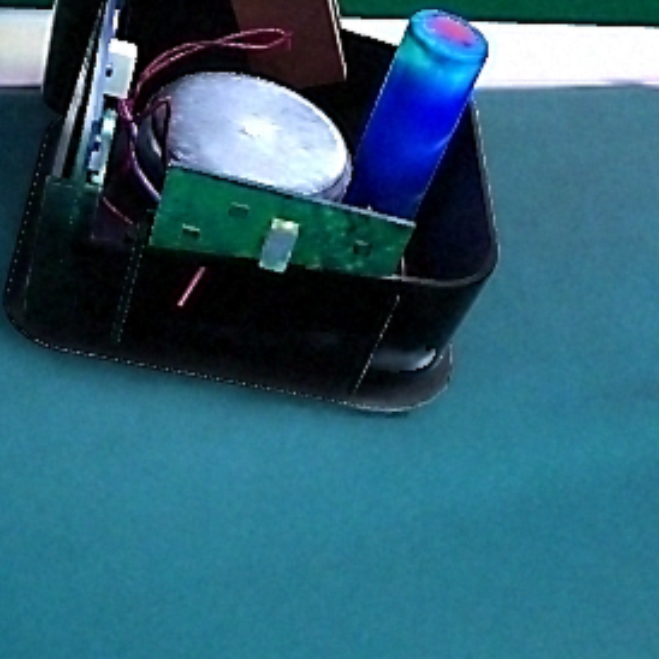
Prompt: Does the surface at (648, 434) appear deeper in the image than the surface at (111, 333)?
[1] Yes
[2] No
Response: [1]

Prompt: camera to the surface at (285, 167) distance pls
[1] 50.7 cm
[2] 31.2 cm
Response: [2]

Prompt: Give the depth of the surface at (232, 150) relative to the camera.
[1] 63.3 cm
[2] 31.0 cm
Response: [2]

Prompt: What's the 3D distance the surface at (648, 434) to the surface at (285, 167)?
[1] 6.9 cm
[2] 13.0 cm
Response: [2]

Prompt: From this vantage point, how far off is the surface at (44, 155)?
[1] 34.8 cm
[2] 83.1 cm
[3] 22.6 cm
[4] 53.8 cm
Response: [1]

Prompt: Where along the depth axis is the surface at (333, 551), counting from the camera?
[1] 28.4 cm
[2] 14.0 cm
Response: [1]

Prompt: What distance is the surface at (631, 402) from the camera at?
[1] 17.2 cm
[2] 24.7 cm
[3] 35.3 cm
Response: [3]

